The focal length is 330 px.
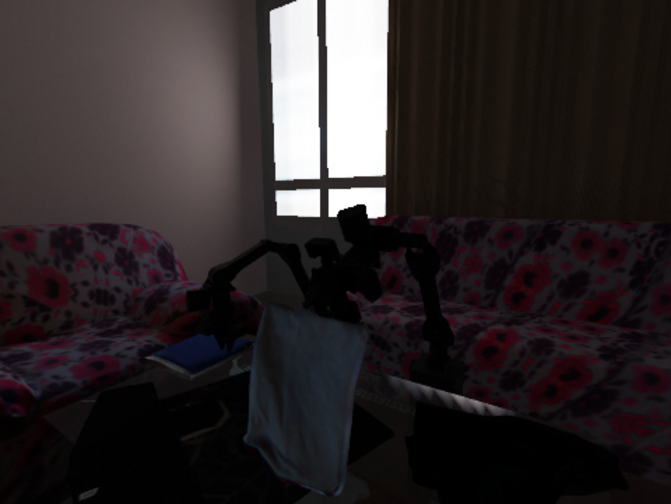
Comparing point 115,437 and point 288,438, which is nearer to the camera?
point 288,438

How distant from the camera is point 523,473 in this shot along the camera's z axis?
0.572m

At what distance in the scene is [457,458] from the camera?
62.7 centimetres

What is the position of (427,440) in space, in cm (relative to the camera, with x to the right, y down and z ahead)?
(19.6, 40.2, 70.5)

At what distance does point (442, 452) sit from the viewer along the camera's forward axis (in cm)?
66.0

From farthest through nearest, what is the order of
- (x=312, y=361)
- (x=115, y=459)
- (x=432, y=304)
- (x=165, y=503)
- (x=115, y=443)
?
(x=432, y=304), (x=115, y=443), (x=115, y=459), (x=165, y=503), (x=312, y=361)

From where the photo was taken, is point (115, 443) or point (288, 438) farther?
point (115, 443)

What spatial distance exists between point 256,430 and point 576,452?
62.6 cm

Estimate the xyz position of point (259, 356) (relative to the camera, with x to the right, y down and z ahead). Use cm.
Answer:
(-14.3, 19.7, 62.8)

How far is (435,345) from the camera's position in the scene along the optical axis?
1.051 m

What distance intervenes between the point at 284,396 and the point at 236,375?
19.69 inches

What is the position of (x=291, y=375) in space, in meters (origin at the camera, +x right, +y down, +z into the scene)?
(-0.076, 0.215, 0.578)

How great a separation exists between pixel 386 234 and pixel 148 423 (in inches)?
28.51

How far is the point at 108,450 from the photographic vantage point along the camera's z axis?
725mm

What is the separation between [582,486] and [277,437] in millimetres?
543

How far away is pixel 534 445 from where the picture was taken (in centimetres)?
65.8

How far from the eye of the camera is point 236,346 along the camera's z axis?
3.848 feet

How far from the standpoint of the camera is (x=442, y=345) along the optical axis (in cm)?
104.5

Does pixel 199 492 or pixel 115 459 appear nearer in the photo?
pixel 199 492

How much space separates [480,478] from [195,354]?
0.899m

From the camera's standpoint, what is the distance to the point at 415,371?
1056 millimetres

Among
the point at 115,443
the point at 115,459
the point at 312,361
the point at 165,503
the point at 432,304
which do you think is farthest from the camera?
the point at 432,304

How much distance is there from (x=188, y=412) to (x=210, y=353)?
11.14 inches
